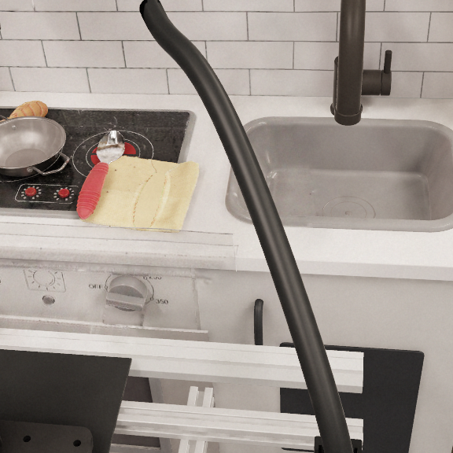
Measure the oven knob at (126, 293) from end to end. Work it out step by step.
True span ≈ 4.0 cm
Opposite edges: (108, 287), (145, 299)
Span in pixels = √((145 - 108)² + (299 - 287)²) = 39 px
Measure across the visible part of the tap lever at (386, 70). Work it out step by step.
True span ≈ 5.2 cm
Opposite edges: (385, 95), (388, 49)
Span in pixels = √((388 - 385)² + (95 - 49)²) = 46 px
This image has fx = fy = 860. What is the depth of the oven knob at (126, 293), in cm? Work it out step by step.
Distance from the camera = focal length · true span / span in pixels = 860 · 4.0 / 39 = 88.2 cm
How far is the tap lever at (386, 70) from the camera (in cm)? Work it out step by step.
Distance from the camera = focal length · true span / span in pixels = 860 · 5.2 / 46 = 97.2 cm
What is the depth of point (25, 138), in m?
0.980
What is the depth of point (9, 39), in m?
1.026
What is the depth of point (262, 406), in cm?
99.2
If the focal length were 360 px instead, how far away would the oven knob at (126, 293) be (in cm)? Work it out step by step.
Distance from the camera = focal length · true span / span in pixels = 360 · 4.0 / 39 = 36.9 cm
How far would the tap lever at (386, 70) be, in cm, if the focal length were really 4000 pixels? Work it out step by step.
Distance from the camera = focal length · true span / span in pixels = 4000 · 5.2 / 46 = 452.2 cm
